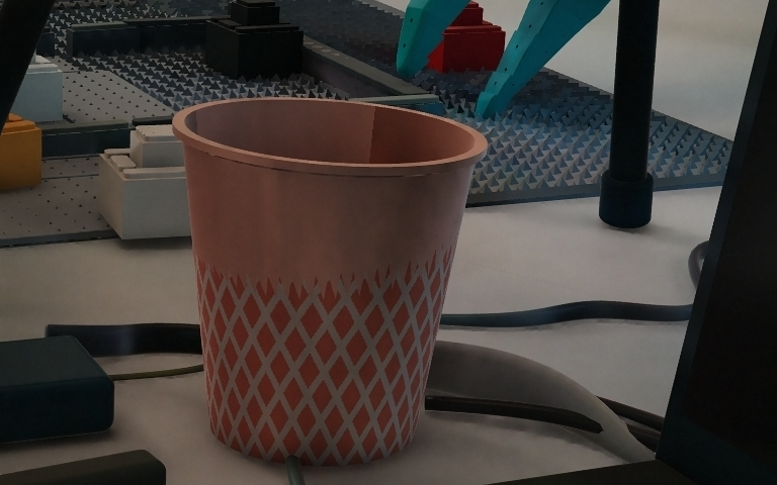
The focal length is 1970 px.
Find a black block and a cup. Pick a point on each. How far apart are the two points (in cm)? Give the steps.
Black block: pixel (244, 38), depth ≈ 84.4 cm
Cup: pixel (273, 192), depth ≈ 43.5 cm
Gap in the image plane ≈ 8.5 cm
Depth gap = 84.4 − 43.5 = 40.9 cm
Straight-line distance = √(gap in the image plane² + depth gap²) = √(8.5² + 40.9²) = 41.8 cm
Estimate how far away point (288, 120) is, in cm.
49.5
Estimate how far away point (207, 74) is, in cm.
85.8
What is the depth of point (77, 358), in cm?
48.1
